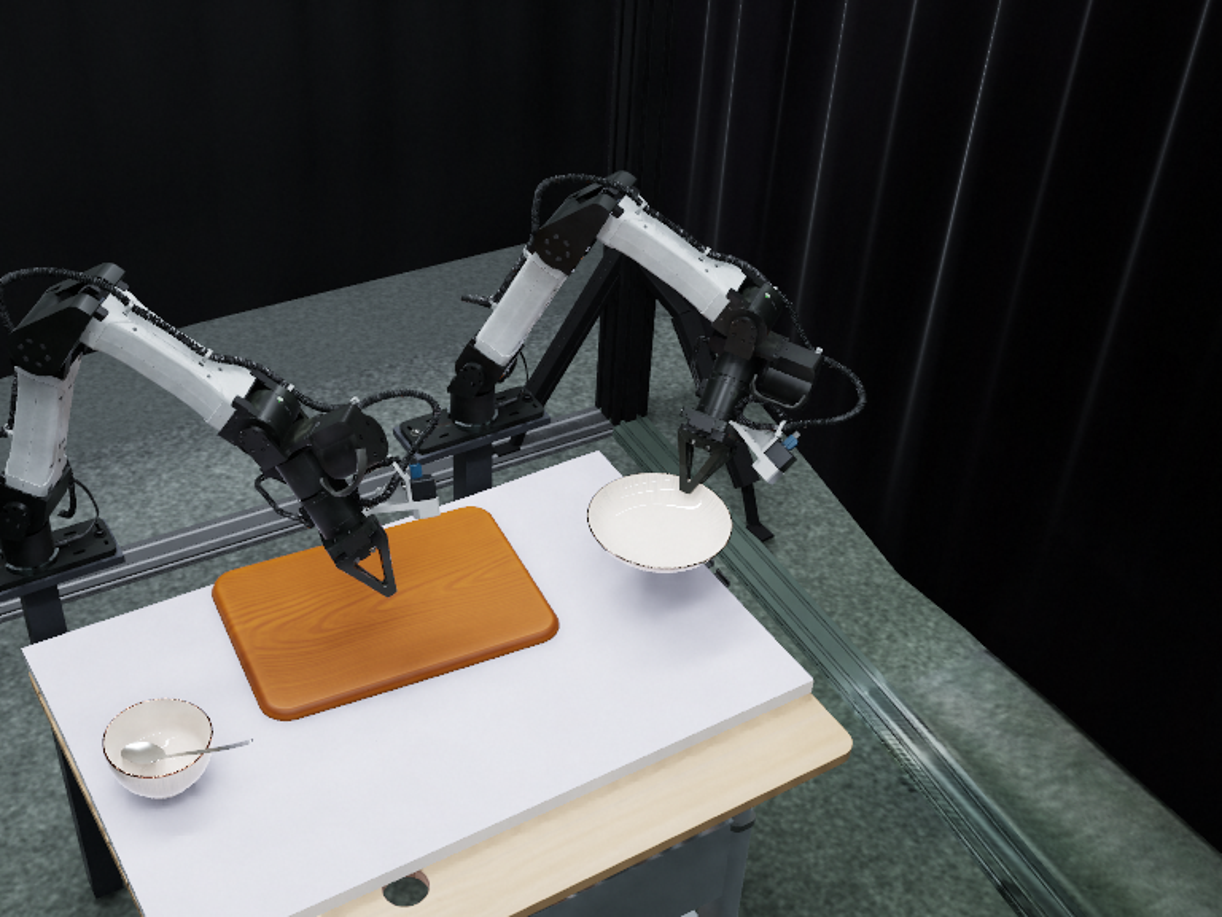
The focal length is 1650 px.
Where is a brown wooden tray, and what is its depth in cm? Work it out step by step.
Location: (462, 585)
Edge pixels: (235, 653), (523, 565)
Size in pixels = √((523 − 235)² + (653 − 565)²) = 301 px
Actual size ≈ 37.3 cm
Distance from the camera = focal length × actual size / size in pixels = 1650 × 37.3 / 301 = 204.5 cm
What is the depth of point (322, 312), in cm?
367.6
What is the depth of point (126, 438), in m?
3.299
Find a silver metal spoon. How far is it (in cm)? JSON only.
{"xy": [158, 753], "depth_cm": 180.5}
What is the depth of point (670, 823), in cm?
182.6
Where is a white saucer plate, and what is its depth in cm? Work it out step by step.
Location: (634, 518)
Edge pixels: (587, 522), (731, 522)
Size in pixels = 731 − 587 = 144 px
Actual size ≈ 17.9 cm
Distance from the camera = focal length × actual size / size in pixels = 1650 × 17.9 / 144 = 205.1 cm
